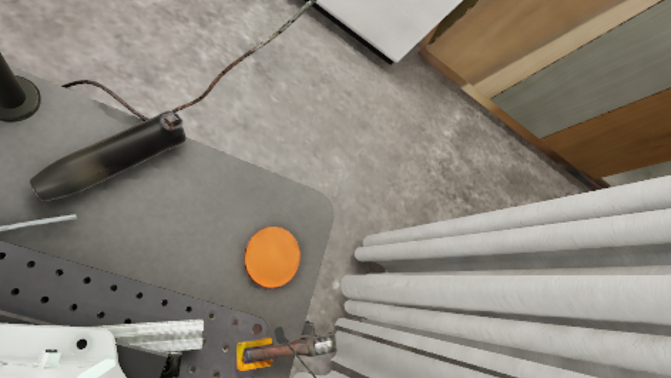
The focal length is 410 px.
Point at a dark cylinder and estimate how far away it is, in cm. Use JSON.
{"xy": [83, 167], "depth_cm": 41.2}
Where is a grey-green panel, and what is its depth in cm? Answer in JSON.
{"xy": [648, 59], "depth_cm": 134.8}
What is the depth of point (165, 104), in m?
1.402
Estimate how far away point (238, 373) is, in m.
0.431
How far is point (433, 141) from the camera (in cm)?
178.2
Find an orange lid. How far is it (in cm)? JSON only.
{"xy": [269, 246], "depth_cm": 49.2}
